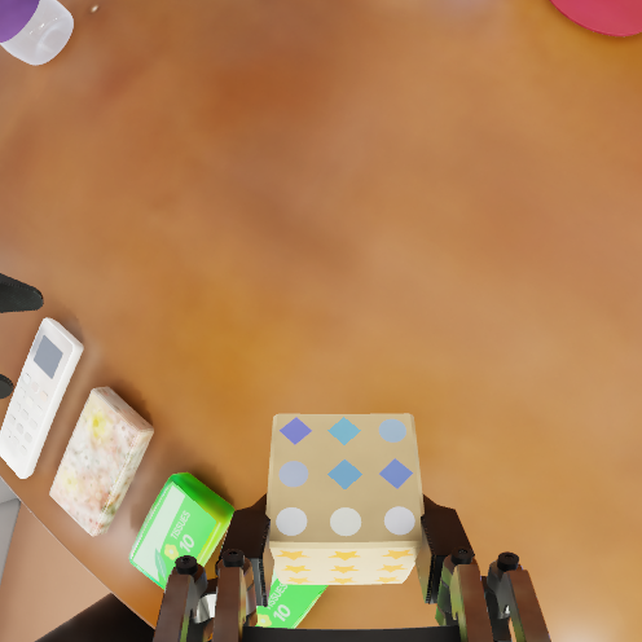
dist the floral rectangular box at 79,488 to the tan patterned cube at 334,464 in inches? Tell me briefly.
Somewhere around 9.6 inches.
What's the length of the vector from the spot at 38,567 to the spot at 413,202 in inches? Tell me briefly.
65.5 inches
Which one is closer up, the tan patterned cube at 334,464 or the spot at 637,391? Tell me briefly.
The tan patterned cube at 334,464, I think.
